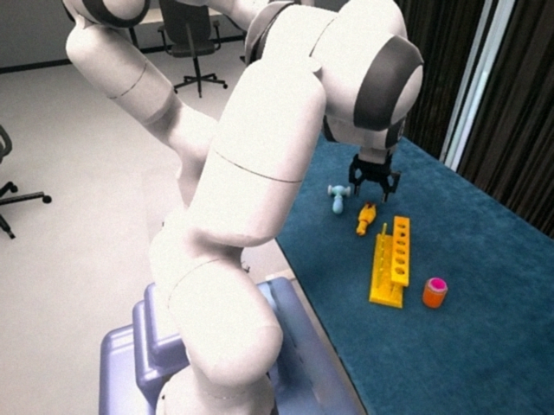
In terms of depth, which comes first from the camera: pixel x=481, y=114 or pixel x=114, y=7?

It looks like pixel x=114, y=7 is nearer.

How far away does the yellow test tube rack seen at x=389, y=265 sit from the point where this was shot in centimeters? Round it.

The depth is 90 cm.

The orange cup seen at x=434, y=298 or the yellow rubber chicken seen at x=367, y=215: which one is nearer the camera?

The orange cup is closer to the camera.

